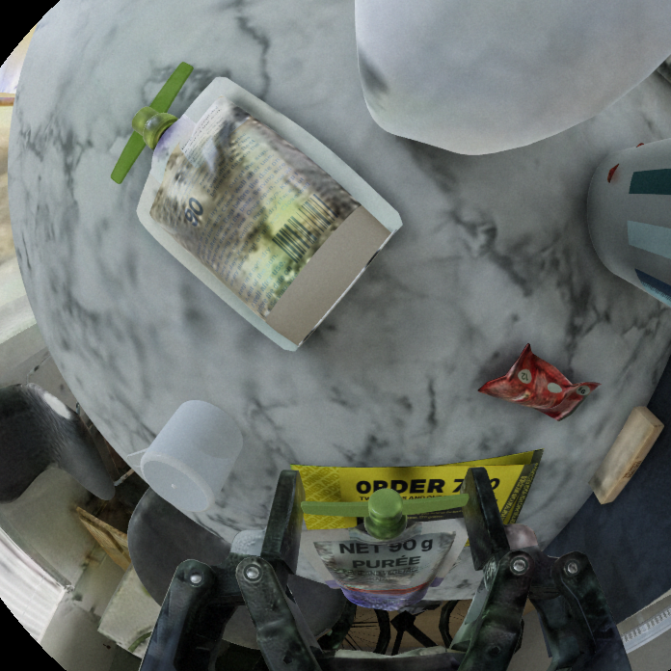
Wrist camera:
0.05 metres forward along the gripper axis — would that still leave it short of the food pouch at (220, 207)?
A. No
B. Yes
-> A
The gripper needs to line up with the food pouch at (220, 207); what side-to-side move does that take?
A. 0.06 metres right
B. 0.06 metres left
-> B
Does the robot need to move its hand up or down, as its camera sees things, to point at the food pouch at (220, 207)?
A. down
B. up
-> B
